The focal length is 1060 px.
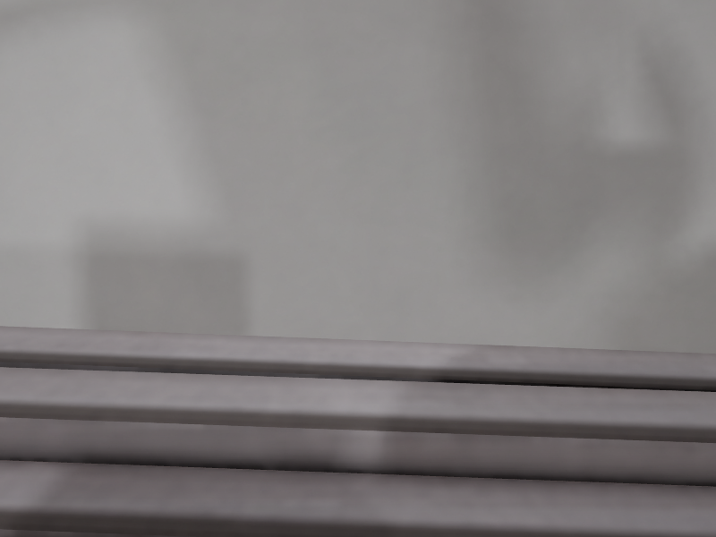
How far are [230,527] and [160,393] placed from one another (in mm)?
14

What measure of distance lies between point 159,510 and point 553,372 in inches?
1.34

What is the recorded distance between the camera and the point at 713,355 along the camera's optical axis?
8.3 centimetres

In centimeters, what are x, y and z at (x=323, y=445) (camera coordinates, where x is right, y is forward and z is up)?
(-0.2, 6.2, -1.0)

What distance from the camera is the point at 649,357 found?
8.3cm

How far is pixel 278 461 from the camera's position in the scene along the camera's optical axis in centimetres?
6.3

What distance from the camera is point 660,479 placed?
6.1 cm

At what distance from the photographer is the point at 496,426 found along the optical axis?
6.2 centimetres

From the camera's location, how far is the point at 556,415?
6.4 cm

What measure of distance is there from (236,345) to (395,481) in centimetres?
2.7

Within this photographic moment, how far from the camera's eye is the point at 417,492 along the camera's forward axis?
59 mm

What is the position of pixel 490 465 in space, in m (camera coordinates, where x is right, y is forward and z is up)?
(0.008, 0.062, -0.012)

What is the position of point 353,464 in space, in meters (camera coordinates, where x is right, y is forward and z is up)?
(0.000, 0.062, -0.012)

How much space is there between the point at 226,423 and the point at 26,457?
12 mm

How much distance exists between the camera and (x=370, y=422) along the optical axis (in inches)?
2.46

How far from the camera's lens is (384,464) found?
62 mm

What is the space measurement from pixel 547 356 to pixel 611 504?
2.5 cm
